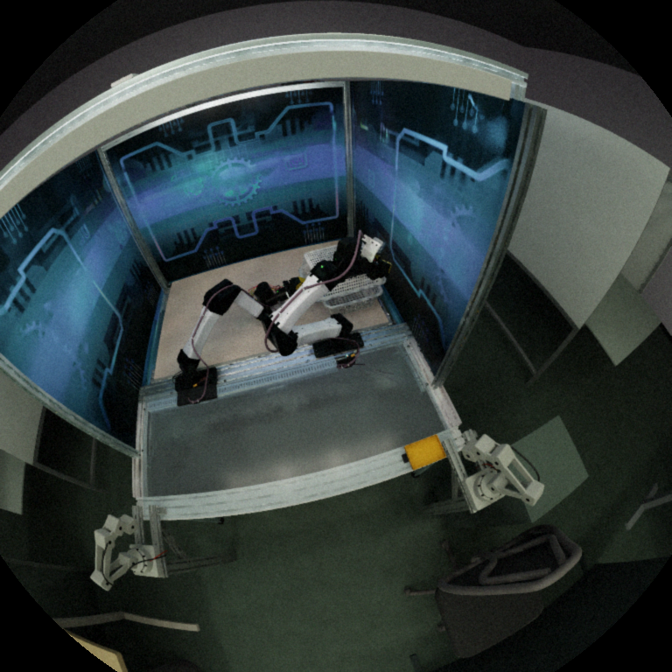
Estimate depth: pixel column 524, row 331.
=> 80.8 in
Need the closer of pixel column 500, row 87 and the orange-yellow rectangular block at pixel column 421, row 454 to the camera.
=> Pixel column 500, row 87
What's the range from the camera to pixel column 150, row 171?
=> 38.3 in
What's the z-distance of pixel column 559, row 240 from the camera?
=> 45.0 in
